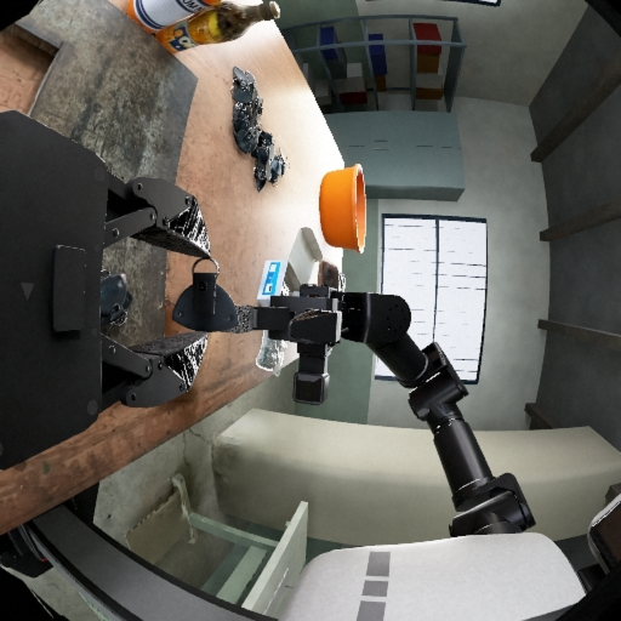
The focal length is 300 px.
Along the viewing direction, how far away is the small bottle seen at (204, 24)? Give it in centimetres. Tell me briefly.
About 23 cm from the camera.
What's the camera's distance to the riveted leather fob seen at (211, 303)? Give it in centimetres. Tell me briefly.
19 cm.
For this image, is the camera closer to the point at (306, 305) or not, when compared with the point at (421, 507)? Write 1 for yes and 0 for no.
1
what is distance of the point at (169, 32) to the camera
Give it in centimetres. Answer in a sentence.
I'd estimate 23 cm.
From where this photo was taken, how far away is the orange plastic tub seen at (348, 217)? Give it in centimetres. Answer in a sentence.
That's 106 cm.
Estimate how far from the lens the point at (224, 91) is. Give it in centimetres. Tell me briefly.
Depth: 43 cm.
